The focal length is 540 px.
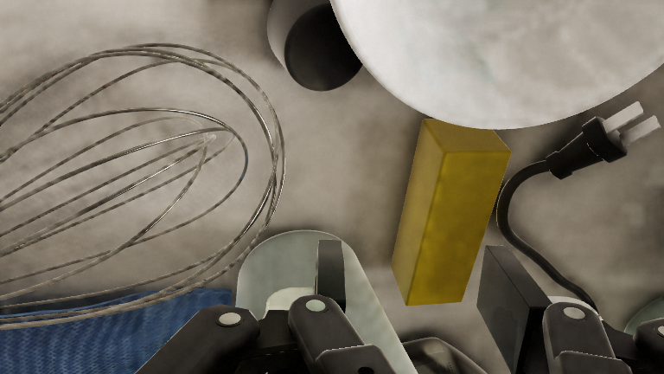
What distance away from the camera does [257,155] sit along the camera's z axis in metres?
0.218

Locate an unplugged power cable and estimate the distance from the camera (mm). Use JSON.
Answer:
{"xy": [592, 145], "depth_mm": 218}

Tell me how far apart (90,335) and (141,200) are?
6.9 centimetres

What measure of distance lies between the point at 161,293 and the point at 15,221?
101 mm

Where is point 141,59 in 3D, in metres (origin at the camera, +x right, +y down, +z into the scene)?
(-0.066, -0.044, 0.187)

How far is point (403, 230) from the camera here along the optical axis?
247 mm

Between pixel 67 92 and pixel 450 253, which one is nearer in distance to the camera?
pixel 67 92

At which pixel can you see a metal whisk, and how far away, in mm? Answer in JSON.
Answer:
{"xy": [47, 75], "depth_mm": 155}

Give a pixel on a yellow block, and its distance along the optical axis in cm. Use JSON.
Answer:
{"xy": [441, 237], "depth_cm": 22.5}

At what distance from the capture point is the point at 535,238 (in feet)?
0.908

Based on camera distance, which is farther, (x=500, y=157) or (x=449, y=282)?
(x=449, y=282)

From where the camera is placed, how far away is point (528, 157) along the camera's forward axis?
0.245 metres

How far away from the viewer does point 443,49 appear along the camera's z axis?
18.9 cm

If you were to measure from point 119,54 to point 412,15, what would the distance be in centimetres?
9.5

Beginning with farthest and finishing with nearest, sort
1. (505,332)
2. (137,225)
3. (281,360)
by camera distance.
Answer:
1. (137,225)
2. (505,332)
3. (281,360)

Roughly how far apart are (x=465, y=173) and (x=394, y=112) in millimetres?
37

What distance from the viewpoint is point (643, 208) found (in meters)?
0.279

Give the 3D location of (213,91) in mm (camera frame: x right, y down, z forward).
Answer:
(-43, -35, 199)

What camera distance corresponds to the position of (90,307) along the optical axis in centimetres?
23.6

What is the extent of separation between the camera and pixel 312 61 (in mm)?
171
